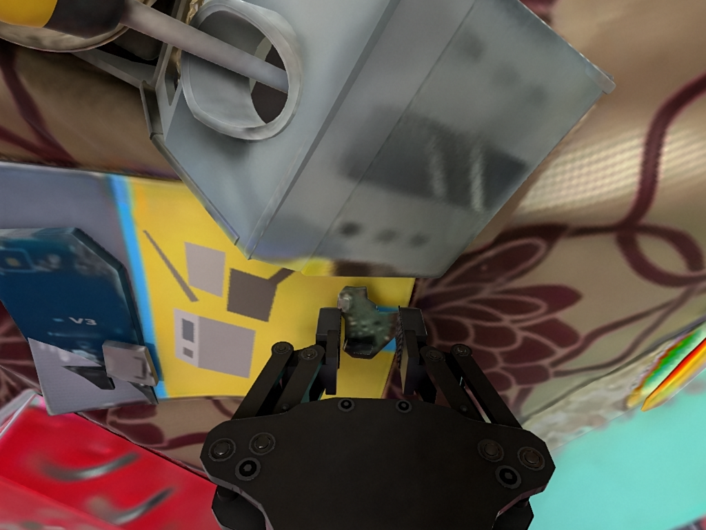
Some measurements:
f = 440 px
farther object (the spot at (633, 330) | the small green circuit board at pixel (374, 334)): The spot at (633, 330).
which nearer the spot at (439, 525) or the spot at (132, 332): The spot at (439, 525).
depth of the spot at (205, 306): 0.203 m.
